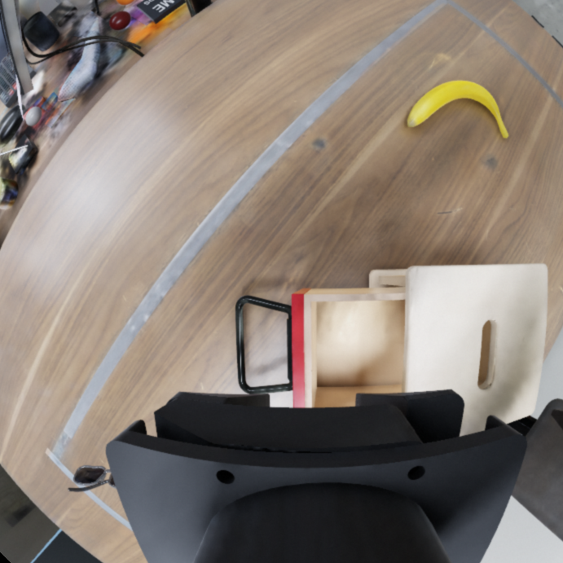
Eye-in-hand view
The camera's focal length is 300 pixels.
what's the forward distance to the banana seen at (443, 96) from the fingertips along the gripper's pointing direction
Looks like 0.141 m.
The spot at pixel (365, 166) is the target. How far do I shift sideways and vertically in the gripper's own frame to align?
Aligning the claw with the spot at pixel (365, 166) in the gripper's own frame takes 0.063 m right and 0.194 m up.
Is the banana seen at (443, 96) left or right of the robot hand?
The banana seen at (443, 96)? right.
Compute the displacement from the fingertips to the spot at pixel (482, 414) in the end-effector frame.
0.147 m right, 0.051 m down and 0.054 m forward in the hand's frame.
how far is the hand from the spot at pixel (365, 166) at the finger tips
roughly 0.259 m
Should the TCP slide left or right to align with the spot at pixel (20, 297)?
It's left for the spot at pixel (20, 297).
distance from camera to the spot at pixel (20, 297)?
Looks like 0.282 m.
